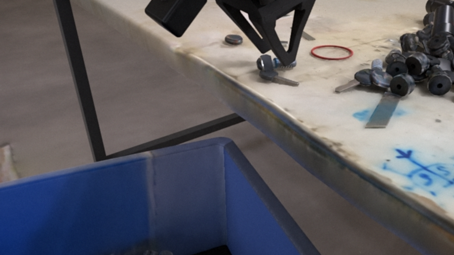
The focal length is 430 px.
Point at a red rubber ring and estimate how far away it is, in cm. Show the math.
Location: (320, 57)
Opposite edges: (310, 52), (353, 52)
Apparent size = 353 - 310 = 43 px
Actual size ≈ 4.9 cm
Depth = focal length * actual size / apparent size = 430 * 4.9 / 43 = 49.0 cm
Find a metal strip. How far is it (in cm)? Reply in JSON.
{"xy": [387, 112], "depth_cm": 37.3}
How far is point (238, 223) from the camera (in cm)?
67.9
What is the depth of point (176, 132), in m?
1.576
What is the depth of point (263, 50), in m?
0.467
